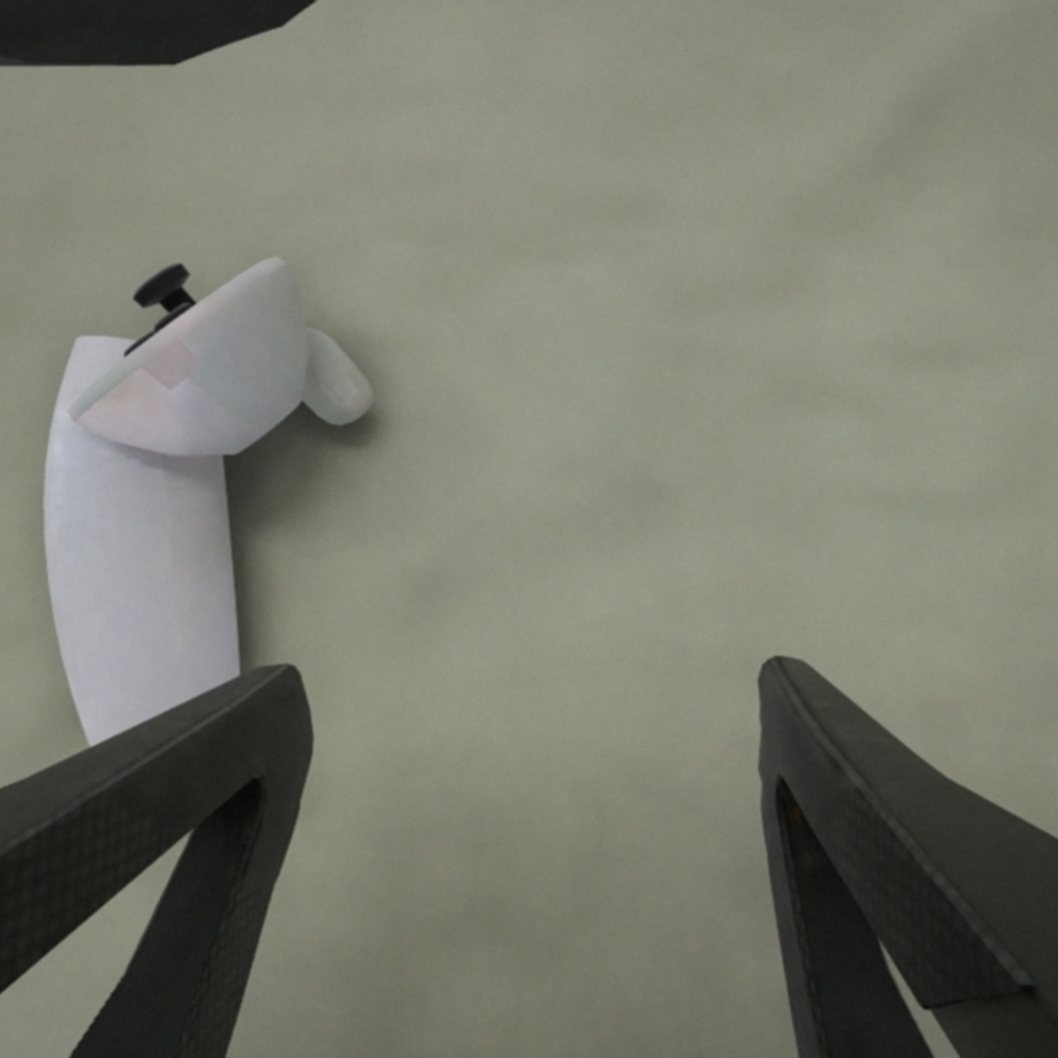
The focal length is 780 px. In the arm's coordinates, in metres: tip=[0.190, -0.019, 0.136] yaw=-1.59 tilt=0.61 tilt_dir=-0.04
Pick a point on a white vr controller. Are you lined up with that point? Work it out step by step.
White vr controller: at (109, 498)
Where the gripper would land if lowered vertically: (567, 656)
Offset right in the image ≈ -0.093 m
Offset up in the image ≈ 0.035 m
Image right, in the arm's axes = (cos(yaw), sin(yaw)) = (cos(-1.59), sin(-1.59)) = (-0.019, -1.000)
Image up, in the arm's axes = (-sin(yaw), cos(yaw)) = (1.000, -0.019)
Move = offset right × image right + offset up × image up = -0.093 × (-0.019, -1.000) + 0.035 × (1.000, -0.019) = (0.037, 0.092) m
Target = tip + move = (0.190, -0.019) + (0.037, 0.092) = (0.227, 0.073) m
Distance to move = √(0.037² + 0.092²) = 0.099 m
Lined up (within 0.02 m)? 0.099 ≥ 0.02, so no
